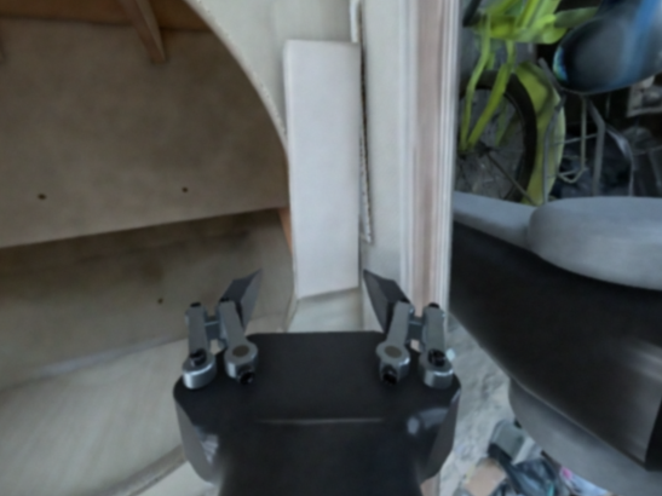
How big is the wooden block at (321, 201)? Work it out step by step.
Physical size ≈ 17.5 cm
Endpoints: (321, 41), (321, 293)
Size in the image = 293 - 41 = 252 px
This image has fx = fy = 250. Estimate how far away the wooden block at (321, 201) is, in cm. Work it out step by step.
Depth = focal length × physical size / size in the image = 250 × 17.5 / 252 = 17.4 cm
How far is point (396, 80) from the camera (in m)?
0.15
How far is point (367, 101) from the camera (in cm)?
17.9
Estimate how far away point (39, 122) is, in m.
0.35
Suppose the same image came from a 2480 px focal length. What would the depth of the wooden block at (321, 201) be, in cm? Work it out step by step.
Depth = focal length × physical size / size in the image = 2480 × 17.5 / 252 = 172.2 cm
